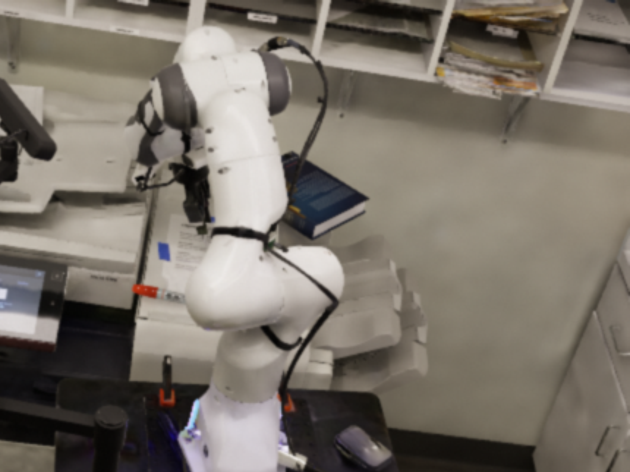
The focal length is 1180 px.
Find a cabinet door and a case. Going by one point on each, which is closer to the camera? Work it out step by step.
Cabinet door: at (583, 458), depth ≈ 311.2 cm
Case: at (367, 450), depth ≈ 208.2 cm
Depths: 208.2 < 311.2
Answer: case
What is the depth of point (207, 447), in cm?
190.9
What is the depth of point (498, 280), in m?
3.158
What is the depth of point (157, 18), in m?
2.465
